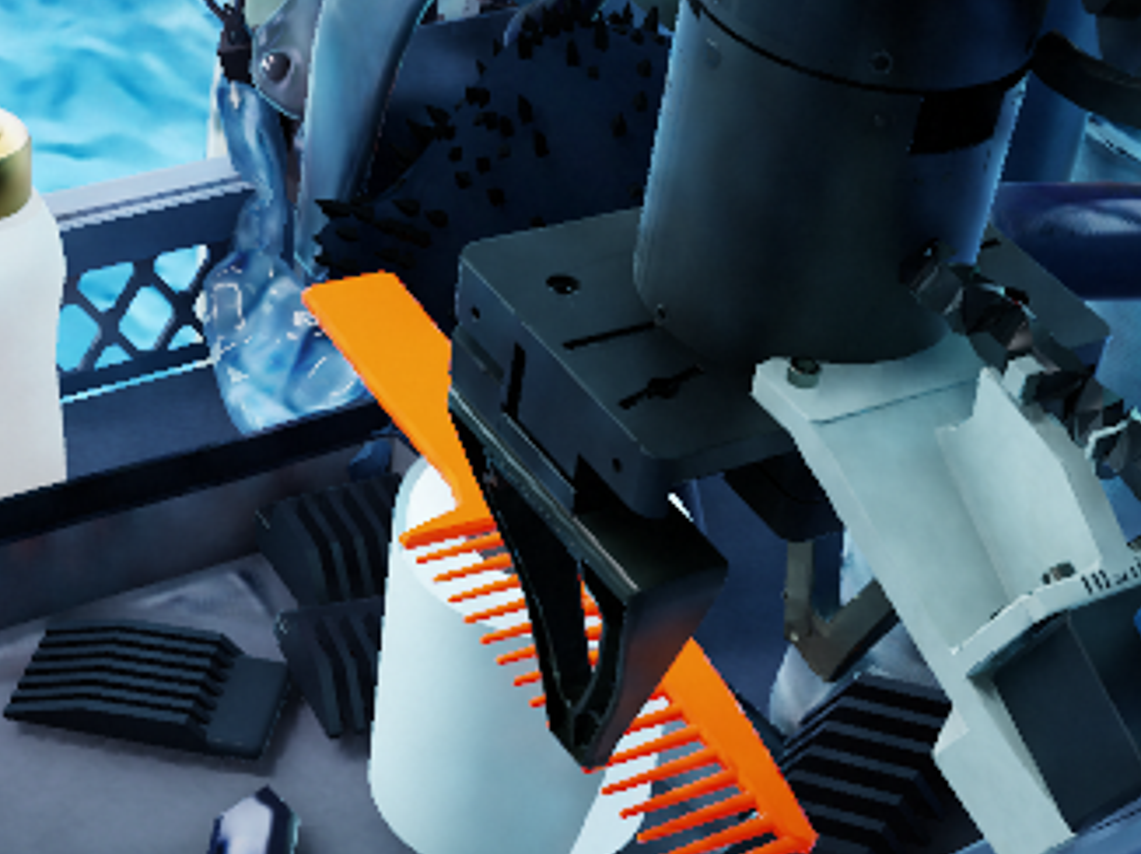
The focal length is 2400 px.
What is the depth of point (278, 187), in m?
0.684
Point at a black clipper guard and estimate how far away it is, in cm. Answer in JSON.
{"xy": [120, 666], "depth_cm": 58.1}
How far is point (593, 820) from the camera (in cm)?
55.6
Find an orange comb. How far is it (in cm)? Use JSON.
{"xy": [369, 302], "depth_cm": 57.3}
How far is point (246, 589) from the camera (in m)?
0.629
